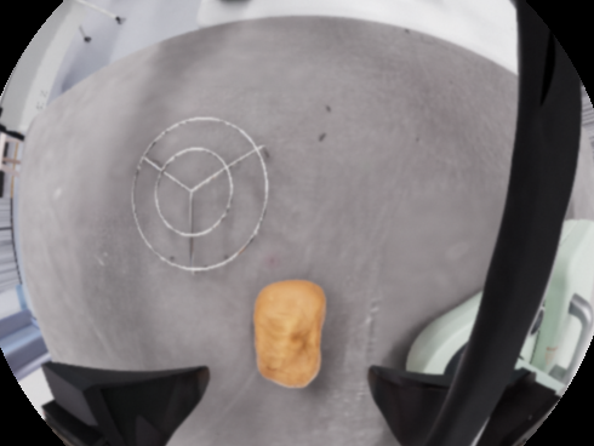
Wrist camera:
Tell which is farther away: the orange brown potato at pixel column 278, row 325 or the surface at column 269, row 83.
Of the orange brown potato at pixel column 278, row 325 and the surface at column 269, row 83, the more remote from the camera is the surface at column 269, row 83.
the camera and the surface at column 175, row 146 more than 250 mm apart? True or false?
False.
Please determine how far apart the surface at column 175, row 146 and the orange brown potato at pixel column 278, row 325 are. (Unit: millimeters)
The direct distance between the surface at column 175, row 146 and the orange brown potato at pixel column 278, row 325 works out to 168 mm.
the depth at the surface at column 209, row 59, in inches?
Measured from the camera, the surface at column 209, row 59 is 6.4 in away.
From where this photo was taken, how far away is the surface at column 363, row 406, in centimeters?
In this image, the depth of the surface at column 363, row 406 is roughly 18.0 cm.
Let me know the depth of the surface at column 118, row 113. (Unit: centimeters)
The camera sees the surface at column 118, row 113 at a depth of 16.3 cm.
